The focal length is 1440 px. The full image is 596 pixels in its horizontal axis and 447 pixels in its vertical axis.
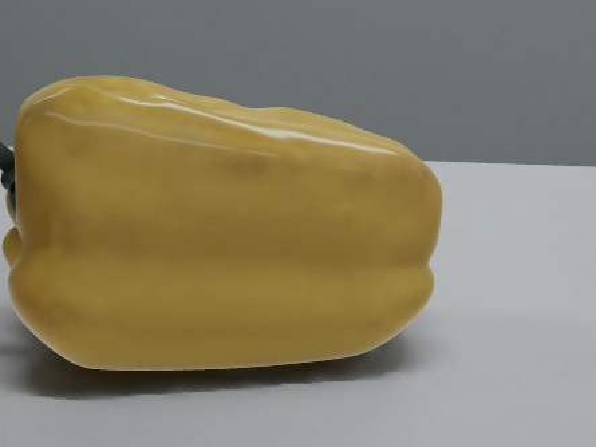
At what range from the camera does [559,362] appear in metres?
0.30

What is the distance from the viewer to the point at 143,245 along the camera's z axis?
267mm

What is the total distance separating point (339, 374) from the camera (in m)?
0.29

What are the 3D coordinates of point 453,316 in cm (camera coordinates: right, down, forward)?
(3.6, 2.2, 33.1)

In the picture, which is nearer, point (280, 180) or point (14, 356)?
point (280, 180)

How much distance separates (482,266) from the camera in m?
0.38

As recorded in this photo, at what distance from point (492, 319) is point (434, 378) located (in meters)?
0.04

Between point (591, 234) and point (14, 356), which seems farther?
point (591, 234)

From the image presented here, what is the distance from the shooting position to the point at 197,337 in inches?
10.84

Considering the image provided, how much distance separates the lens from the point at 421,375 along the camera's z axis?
291mm

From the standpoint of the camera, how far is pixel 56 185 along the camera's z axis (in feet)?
0.86

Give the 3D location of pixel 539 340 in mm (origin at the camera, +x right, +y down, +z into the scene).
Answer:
(53, 26, 314)

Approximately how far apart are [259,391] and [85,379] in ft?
0.12

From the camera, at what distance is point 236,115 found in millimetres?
288

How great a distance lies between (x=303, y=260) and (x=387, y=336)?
26 mm

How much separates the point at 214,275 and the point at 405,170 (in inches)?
1.69

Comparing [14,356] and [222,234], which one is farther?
[14,356]

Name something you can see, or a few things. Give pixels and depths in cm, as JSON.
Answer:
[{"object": "yellow pepper", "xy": [166, 206], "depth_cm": 26.6}]
